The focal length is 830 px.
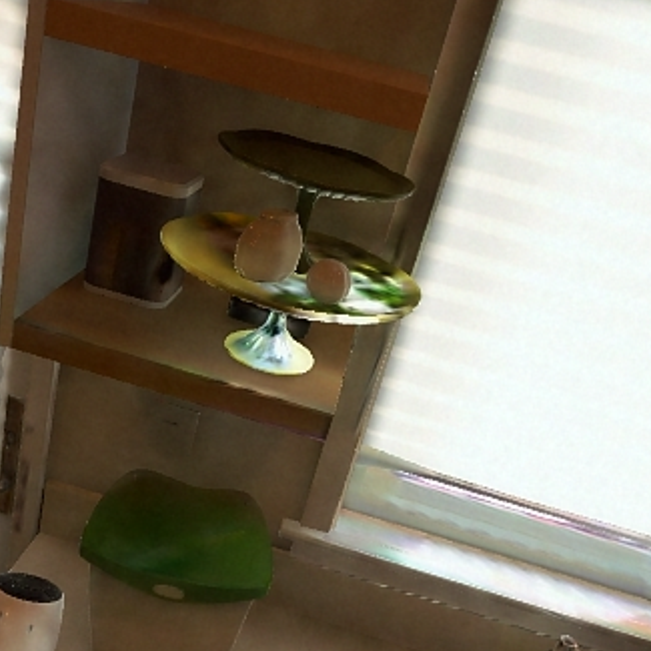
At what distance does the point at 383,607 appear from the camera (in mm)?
1371

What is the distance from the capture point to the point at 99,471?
4.500ft

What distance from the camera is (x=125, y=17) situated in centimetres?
82.1

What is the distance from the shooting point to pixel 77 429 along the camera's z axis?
134.9 cm

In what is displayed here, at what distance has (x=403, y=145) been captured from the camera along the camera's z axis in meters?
1.142

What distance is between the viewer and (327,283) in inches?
35.04

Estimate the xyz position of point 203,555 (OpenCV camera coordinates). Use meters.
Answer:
(-0.168, 0.317, 1.122)

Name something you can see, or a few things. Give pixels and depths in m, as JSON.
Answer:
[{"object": "small round brown ball", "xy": [337, 285], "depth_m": 0.894}, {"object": "small cake stand", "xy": [373, 179], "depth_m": 0.973}, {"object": "bin", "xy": [165, 535], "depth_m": 1.136}]

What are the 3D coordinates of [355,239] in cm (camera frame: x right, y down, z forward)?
(4.1, -12.1, 119.1)

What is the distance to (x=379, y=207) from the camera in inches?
46.16

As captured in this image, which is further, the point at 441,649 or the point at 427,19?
the point at 441,649

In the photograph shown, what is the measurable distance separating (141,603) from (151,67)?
735 mm

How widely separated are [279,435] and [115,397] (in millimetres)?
273

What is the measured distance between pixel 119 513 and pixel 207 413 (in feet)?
0.749

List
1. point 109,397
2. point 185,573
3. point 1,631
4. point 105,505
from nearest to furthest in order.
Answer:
1. point 1,631
2. point 185,573
3. point 105,505
4. point 109,397

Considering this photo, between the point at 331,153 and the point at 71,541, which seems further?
the point at 71,541

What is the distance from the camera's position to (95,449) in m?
1.358

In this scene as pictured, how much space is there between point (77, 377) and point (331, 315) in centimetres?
61.6
